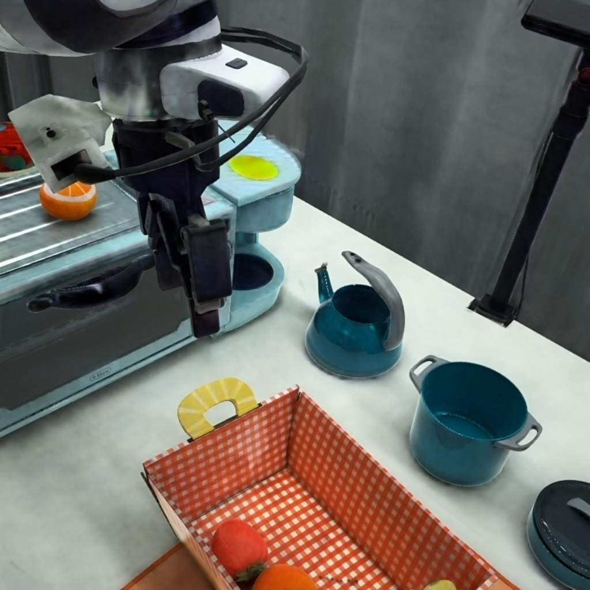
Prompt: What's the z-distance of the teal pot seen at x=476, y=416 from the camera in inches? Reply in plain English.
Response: The depth of the teal pot seen at x=476, y=416 is 32.1 inches.

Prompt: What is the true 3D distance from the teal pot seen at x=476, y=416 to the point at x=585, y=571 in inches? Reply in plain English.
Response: The point at x=585, y=571 lies at a distance from the teal pot seen at x=476, y=416 of about 8.4 inches.

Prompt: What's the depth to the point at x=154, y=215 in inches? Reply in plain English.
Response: The camera is separated from the point at x=154, y=215 by 21.2 inches.

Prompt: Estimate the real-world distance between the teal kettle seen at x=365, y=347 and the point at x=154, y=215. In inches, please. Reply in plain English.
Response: The straight-line distance between the teal kettle seen at x=365, y=347 and the point at x=154, y=215 is 14.8 inches.

